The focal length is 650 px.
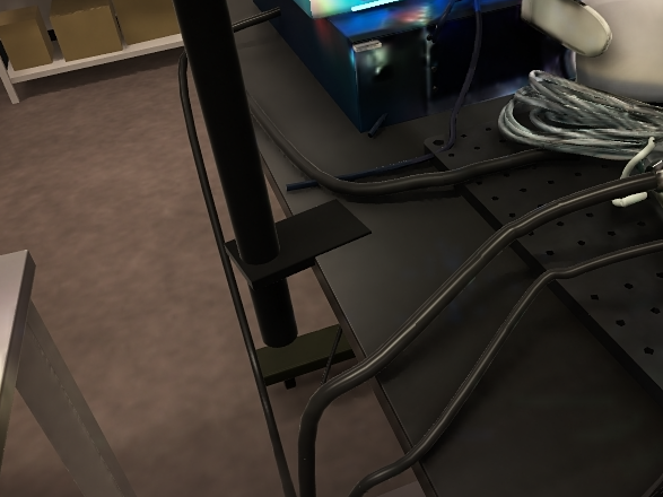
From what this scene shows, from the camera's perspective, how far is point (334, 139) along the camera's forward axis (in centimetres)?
64.2

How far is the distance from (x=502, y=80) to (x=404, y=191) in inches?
8.32

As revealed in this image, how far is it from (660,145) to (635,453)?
24.0cm

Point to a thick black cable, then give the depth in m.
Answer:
(394, 349), 0.384 m

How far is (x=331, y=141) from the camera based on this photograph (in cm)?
63.9

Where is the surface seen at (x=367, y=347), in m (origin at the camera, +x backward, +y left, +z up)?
(-0.421, -0.024, -0.064)

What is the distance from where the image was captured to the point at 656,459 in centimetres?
33.8

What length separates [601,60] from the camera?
57.5cm

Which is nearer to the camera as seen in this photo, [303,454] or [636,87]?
[303,454]

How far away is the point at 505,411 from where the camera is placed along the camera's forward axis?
37.1 centimetres

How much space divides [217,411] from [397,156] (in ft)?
3.357

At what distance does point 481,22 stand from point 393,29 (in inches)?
3.23

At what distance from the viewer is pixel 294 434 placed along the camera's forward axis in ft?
4.574

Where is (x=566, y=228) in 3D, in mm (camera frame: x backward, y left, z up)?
(-475, -173, 15)

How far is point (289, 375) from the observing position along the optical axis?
1422mm

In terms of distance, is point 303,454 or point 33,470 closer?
point 303,454

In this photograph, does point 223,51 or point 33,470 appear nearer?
point 223,51

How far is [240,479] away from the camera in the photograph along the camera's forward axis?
132.2 centimetres

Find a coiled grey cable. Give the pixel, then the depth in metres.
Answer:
(624, 116), 0.533 metres
